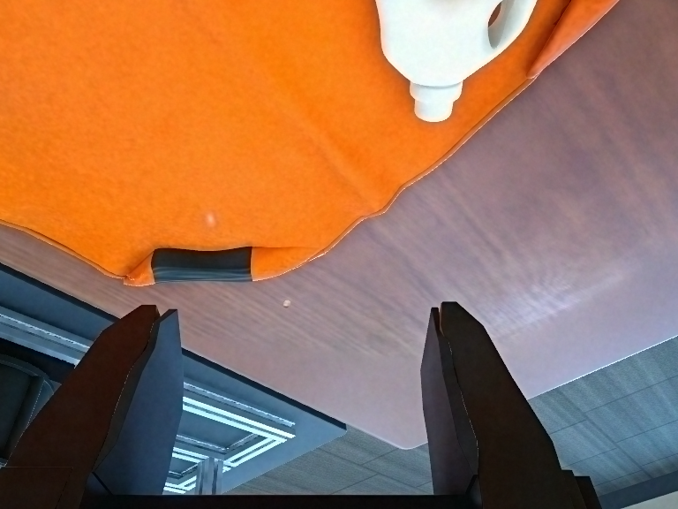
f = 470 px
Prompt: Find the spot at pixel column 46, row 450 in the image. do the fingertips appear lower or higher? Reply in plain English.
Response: The fingertips are higher in the image.

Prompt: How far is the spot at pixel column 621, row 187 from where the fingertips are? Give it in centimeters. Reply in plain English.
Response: I'd put it at 20.9 cm.

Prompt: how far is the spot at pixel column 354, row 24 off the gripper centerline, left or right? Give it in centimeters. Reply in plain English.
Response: Maybe 1.3 cm right.

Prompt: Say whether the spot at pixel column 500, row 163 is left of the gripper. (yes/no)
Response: no

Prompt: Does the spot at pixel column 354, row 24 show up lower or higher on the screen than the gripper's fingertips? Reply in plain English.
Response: In the image, the spot at pixel column 354, row 24 appears higher than the gripper's fingertips.

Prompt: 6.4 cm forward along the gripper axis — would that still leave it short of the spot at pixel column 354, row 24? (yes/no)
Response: yes

